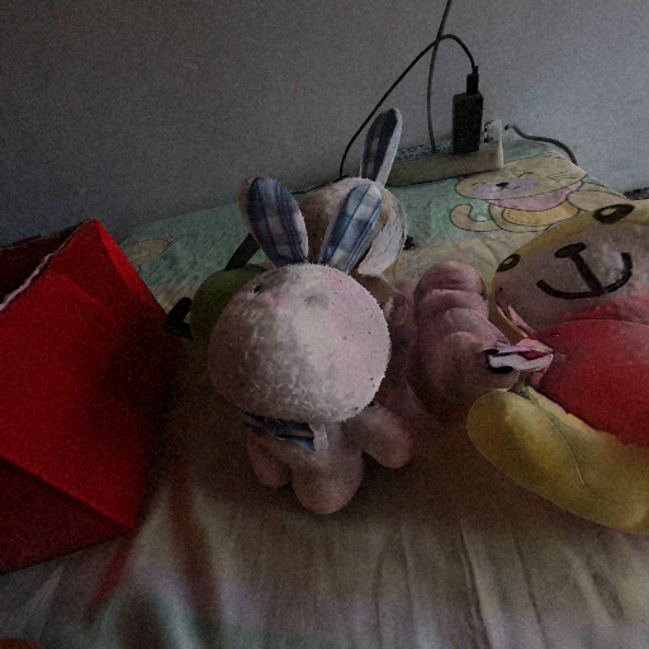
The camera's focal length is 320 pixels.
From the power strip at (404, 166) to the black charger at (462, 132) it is 82 millimeters.
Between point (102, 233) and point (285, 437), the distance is 215 millimeters.
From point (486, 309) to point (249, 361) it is 131 millimeters.
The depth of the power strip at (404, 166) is 459 millimeters.
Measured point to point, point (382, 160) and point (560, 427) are 171 millimeters apart.
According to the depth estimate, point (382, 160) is 200 millimeters from the camera.
